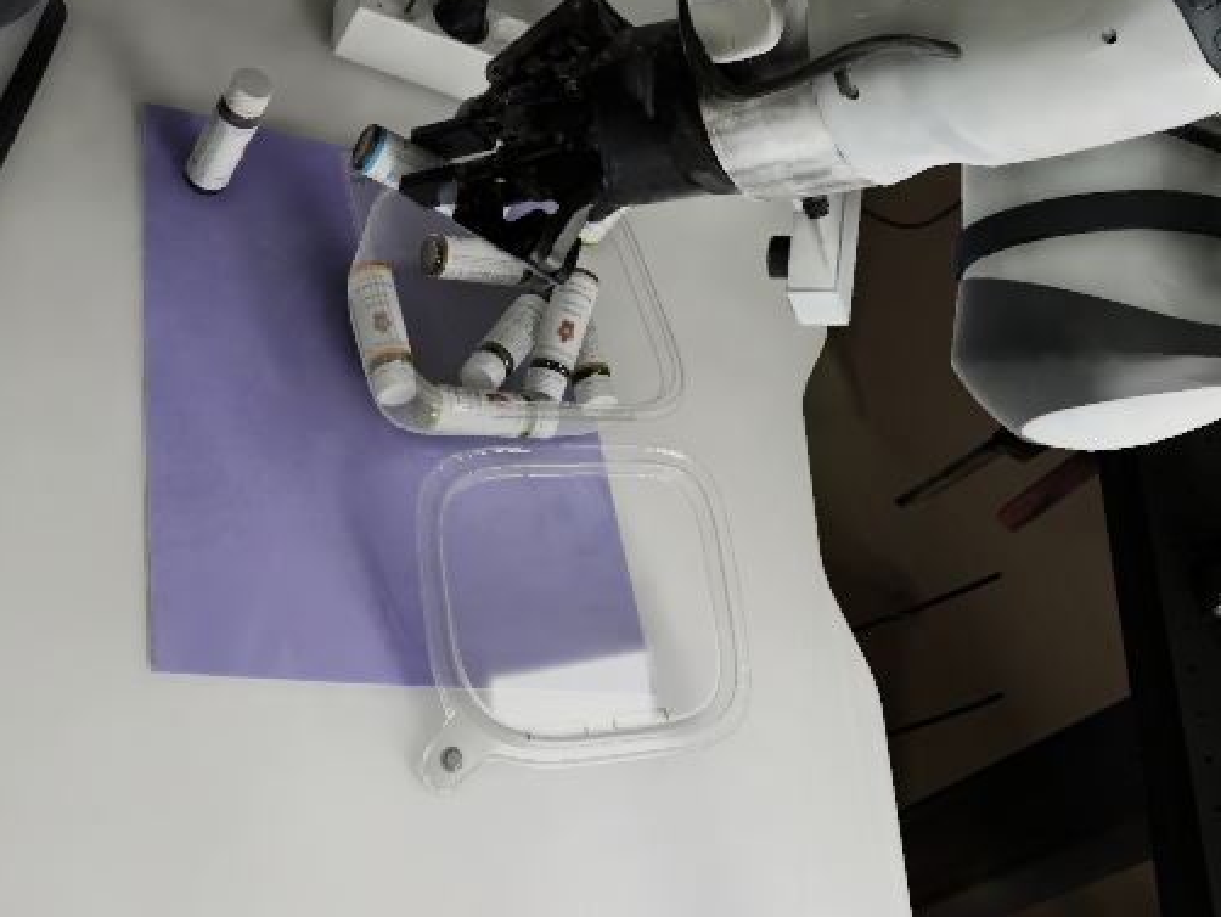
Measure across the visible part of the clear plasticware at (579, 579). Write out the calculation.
Physical size ≈ 15.5 cm
Opposite edges: (575, 442), (586, 765)
Size in pixels = √((586 - 575)² + (765 - 442)²) = 323 px
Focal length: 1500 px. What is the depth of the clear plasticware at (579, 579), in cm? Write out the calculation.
Distance from the camera = focal length × physical size / size in pixels = 1500 × 15.5 / 323 = 72.0 cm
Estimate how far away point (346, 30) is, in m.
0.90
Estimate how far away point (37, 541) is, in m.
0.65
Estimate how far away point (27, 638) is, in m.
0.62
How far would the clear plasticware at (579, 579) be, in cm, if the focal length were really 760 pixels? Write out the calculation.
Distance from the camera = focal length × physical size / size in pixels = 760 × 15.5 / 323 = 36.5 cm
